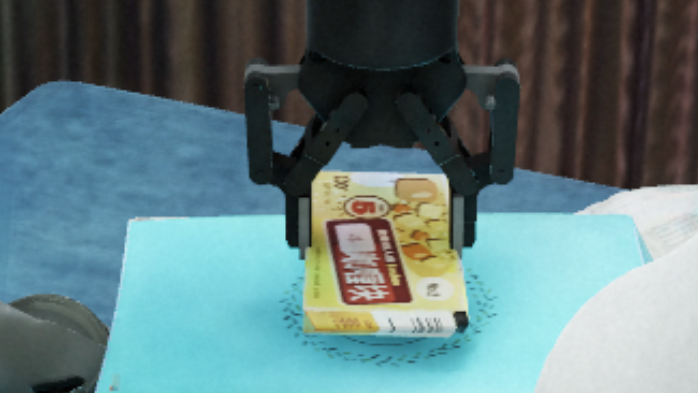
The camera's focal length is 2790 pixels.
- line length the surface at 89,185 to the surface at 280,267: 0.4 m
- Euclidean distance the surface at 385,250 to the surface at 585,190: 0.4 m
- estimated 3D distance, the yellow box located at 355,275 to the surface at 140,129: 0.5 m
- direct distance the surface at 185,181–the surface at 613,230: 0.4 m
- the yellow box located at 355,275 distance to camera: 1.4 m
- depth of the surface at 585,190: 1.8 m
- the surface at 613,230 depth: 1.5 m
